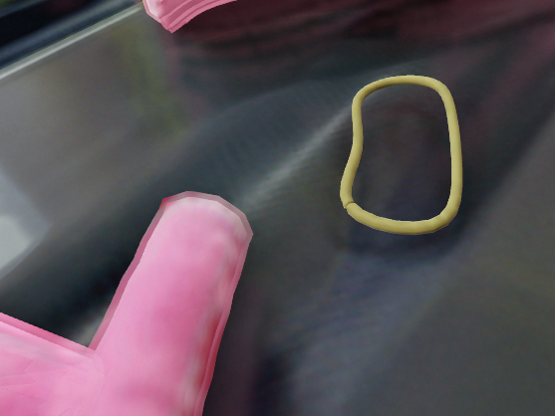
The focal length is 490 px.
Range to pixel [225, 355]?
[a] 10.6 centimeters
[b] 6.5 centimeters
b
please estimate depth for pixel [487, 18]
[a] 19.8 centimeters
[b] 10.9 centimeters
b
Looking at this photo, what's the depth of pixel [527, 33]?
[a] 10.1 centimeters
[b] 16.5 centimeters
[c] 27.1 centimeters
a
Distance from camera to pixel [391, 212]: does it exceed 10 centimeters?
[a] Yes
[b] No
b
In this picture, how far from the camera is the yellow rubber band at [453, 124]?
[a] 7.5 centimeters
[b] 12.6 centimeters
a
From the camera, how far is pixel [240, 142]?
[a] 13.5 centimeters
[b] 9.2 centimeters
b
